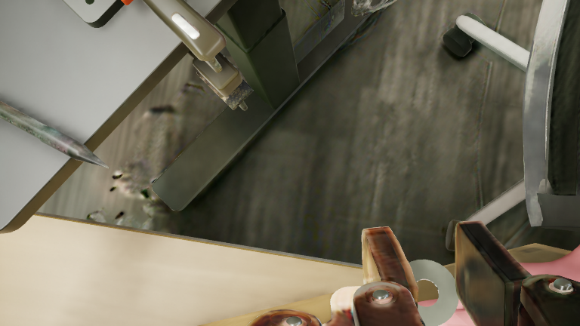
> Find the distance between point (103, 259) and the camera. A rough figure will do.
21 inches
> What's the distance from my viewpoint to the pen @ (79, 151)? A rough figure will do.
15 inches
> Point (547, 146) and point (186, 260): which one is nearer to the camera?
point (186, 260)
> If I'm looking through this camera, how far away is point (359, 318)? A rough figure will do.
5 inches
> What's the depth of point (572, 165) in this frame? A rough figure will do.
27 inches
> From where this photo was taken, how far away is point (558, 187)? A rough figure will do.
28 inches
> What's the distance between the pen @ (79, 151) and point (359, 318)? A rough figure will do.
12 inches
